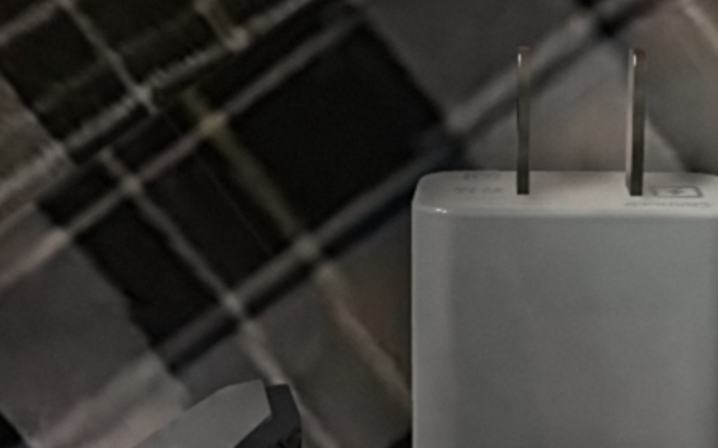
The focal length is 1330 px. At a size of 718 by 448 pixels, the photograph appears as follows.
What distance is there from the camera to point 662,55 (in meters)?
0.155

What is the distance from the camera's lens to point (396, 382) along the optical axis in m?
0.169

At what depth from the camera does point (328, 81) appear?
0.161 metres

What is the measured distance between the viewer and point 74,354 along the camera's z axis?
17.3 centimetres

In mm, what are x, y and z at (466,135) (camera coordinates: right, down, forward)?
(13, -11, 160)

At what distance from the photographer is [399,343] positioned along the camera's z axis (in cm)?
16.8

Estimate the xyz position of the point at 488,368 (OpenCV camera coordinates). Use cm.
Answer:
(1.4, 1.6, 14.4)

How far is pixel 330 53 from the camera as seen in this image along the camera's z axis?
0.160m

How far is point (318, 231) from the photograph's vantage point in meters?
0.165

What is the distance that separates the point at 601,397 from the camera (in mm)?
144
